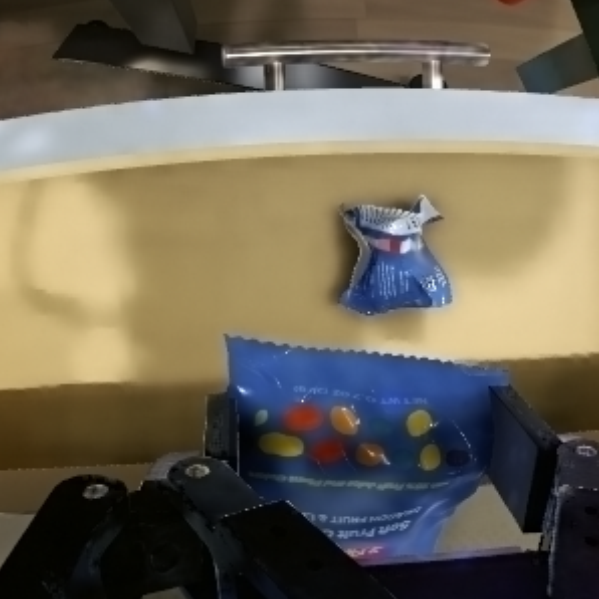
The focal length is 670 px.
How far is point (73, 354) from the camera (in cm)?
38.4
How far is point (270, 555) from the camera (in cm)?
9.0
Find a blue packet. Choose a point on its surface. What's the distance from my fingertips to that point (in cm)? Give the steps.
Where the fingertips would meet: pixel (357, 414), depth ≈ 17.3 cm
Blue packet: pixel (382, 288), depth ≈ 36.2 cm
Forward = object depth - fingertip depth = 36.2 - 17.3 = 18.9 cm
Right of the fingertips ≈ 4.4 cm
Down from the fingertips ≈ -6.5 cm
Total distance = √(forward² + right² + down²) = √(18.9² + 4.4² + (-6.5)²) = 20.5 cm
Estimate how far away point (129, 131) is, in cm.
22.0
